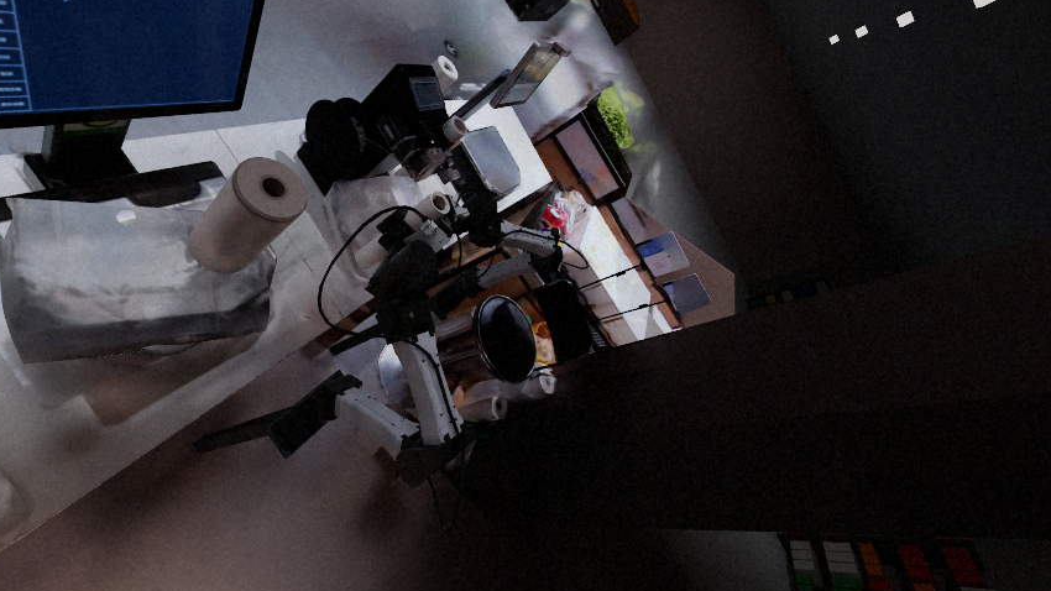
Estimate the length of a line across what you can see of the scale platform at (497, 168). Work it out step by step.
True size: about 31.8 cm
Endpoints: (474, 129), (512, 192)
Size in the image = sqrt((512 - 474)^2 + (192 - 129)^2) = 74 px
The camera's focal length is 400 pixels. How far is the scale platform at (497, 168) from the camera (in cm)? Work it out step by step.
Distance from the camera = focal length * true size / size in the image = 400 * 31.8 / 74 = 171.9 cm
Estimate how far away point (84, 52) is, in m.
0.50
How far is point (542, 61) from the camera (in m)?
1.52
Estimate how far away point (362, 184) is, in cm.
127.6
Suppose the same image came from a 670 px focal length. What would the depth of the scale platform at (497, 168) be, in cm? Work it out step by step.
Distance from the camera = focal length * true size / size in the image = 670 * 31.8 / 74 = 287.9 cm
